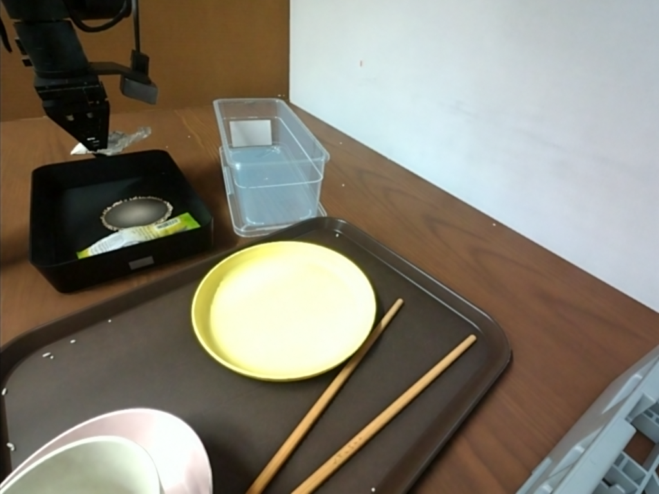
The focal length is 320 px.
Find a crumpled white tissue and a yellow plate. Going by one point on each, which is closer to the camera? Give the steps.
Crumpled white tissue: at (116, 142), depth ≈ 46.4 cm
Yellow plate: at (288, 295), depth ≈ 36.3 cm
Depths: 36.3 < 46.4
Answer: yellow plate
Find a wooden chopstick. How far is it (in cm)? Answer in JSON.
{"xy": [311, 484], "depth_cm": 22.1}
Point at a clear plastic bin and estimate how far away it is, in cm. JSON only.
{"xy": [262, 144], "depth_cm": 69.1}
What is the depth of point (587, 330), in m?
0.36
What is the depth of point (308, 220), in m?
0.47
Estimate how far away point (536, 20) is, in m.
0.42
